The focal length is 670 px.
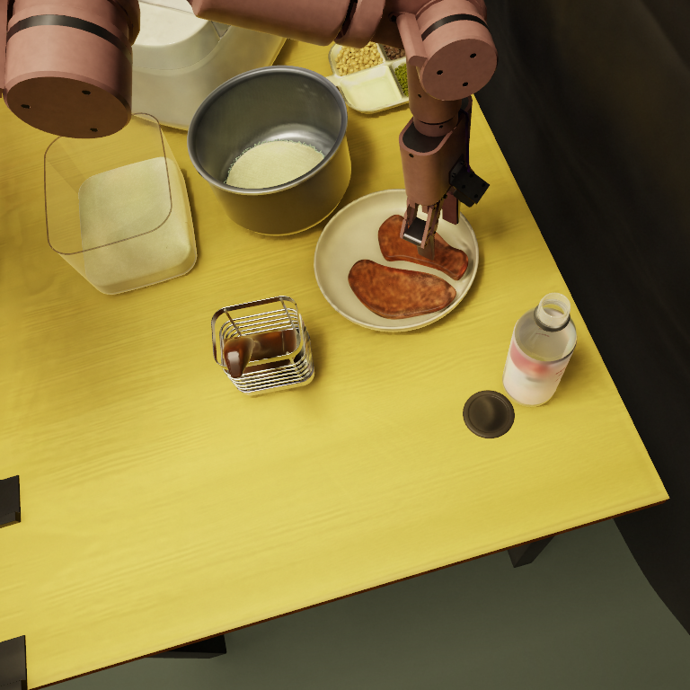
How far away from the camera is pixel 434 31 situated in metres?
0.456

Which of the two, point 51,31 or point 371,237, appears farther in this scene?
point 371,237

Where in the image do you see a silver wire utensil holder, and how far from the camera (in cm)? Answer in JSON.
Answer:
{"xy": [280, 381], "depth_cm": 78.2}

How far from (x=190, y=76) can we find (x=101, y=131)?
53.5 centimetres

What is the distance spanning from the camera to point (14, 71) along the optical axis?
34.2 centimetres

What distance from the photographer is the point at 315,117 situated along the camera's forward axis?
0.936 m

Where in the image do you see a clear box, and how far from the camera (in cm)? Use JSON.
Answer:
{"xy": [66, 179], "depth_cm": 91.9}

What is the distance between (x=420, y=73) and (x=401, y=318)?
0.383m

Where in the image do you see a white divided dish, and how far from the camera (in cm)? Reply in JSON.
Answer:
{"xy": [361, 90], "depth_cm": 100.0}

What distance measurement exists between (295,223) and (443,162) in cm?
27.5

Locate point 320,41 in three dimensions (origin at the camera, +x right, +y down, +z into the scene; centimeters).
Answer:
(-1.7, -20.7, 45.6)

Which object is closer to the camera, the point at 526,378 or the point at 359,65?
the point at 526,378

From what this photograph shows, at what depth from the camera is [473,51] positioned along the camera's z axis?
1.499ft

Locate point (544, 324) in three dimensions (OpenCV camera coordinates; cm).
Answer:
(18.3, -1.8, 61.0)

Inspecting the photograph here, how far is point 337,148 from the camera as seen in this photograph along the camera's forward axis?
807 mm

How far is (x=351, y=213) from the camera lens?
885 millimetres

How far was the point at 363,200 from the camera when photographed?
0.880m

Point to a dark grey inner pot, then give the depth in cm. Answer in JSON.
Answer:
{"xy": [291, 204], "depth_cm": 83.3}

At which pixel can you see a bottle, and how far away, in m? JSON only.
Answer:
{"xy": [550, 322], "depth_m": 0.602}

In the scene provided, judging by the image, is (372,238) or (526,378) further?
(372,238)

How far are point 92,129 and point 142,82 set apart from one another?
1.878 feet

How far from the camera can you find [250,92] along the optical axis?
2.968ft

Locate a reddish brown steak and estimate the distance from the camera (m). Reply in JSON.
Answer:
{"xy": [378, 280], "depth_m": 0.839}
